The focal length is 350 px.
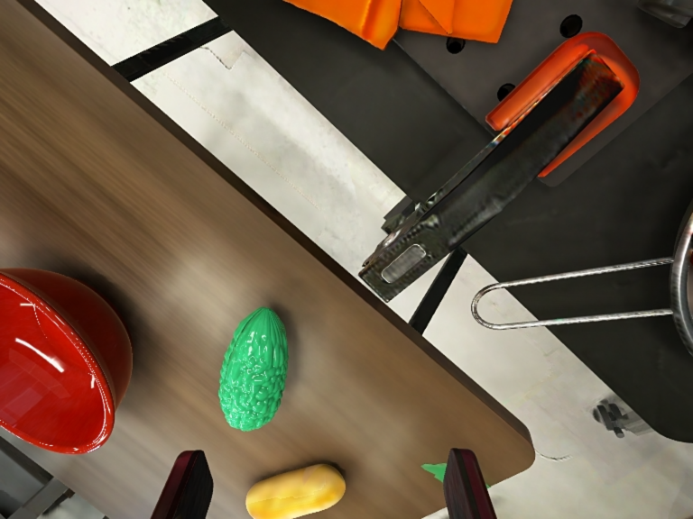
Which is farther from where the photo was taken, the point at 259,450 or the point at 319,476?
the point at 259,450

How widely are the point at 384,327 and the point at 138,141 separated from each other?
18.9cm

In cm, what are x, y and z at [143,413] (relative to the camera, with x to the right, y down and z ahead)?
(-18.3, 13.9, 31.5)

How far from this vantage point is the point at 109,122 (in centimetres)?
21.2

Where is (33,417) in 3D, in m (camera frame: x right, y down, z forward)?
(-0.253, 0.128, 0.282)

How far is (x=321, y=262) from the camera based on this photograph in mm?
213

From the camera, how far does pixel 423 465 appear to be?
9.99 inches

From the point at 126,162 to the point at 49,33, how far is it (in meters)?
0.078

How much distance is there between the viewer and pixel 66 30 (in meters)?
0.209

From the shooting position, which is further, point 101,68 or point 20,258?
point 20,258

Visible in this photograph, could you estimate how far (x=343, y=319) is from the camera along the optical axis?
223mm

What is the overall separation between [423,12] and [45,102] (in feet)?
0.774

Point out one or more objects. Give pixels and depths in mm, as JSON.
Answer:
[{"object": "yellow bread roll", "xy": [291, 504], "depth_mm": 271}, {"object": "metal strainer", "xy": [678, 269], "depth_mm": 120}, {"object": "green bumpy toy vegetable", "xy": [259, 335], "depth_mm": 206}]

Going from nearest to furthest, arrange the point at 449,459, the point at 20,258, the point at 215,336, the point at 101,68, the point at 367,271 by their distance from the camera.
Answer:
1. the point at 449,459
2. the point at 367,271
3. the point at 101,68
4. the point at 215,336
5. the point at 20,258

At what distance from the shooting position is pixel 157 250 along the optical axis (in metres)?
0.240

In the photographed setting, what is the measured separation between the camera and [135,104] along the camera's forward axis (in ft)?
0.666

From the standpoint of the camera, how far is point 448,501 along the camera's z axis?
104 mm

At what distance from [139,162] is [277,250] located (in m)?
0.102
